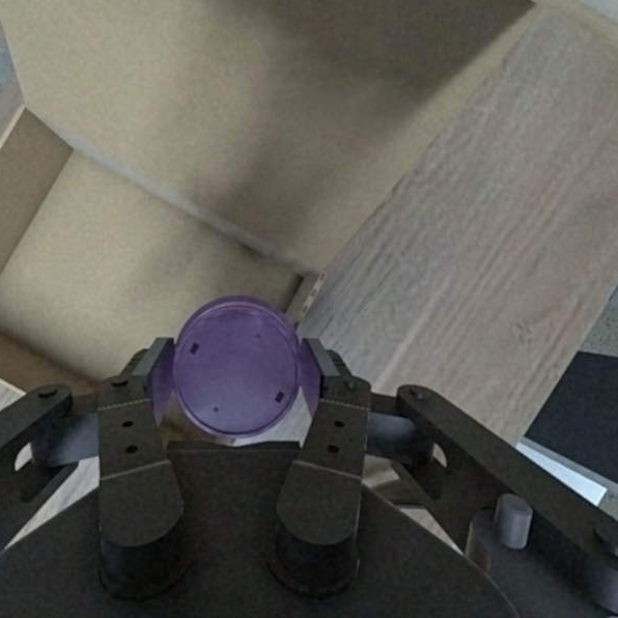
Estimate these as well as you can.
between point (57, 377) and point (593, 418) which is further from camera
Between point (593, 418) and point (57, 377), the one that lies farther from the camera is point (593, 418).
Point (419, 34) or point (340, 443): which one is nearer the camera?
In the comparison between point (419, 34) and point (340, 443), the closer to the camera is point (340, 443).
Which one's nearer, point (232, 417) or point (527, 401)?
Of point (232, 417) and point (527, 401), the shallower in depth is point (232, 417).
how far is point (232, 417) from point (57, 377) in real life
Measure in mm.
The 3D distance between point (57, 377) and point (232, 417) comes to 161 mm.
